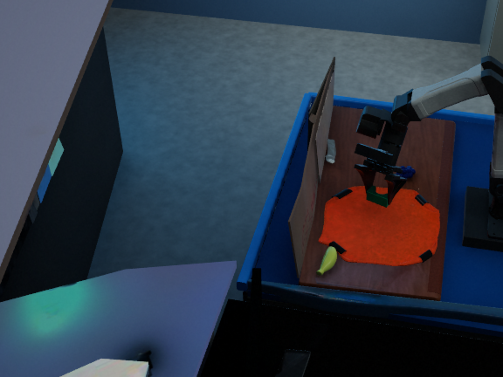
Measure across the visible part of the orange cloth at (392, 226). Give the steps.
Physical size ≈ 30.0 cm
Endpoints: (324, 221), (439, 231)
Size in pixels = √((439 - 324)² + (231 - 221)²) = 115 px
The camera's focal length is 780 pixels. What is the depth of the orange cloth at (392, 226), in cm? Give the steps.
Depth = focal length · physical size / size in pixels = 780 · 30.0 / 115 = 203.5 cm
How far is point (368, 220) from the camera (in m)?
2.05
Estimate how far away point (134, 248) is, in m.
3.00
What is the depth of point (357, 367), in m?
1.73
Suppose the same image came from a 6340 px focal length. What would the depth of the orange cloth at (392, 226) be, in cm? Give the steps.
Depth = focal length · physical size / size in pixels = 6340 · 30.0 / 115 = 1653.9 cm
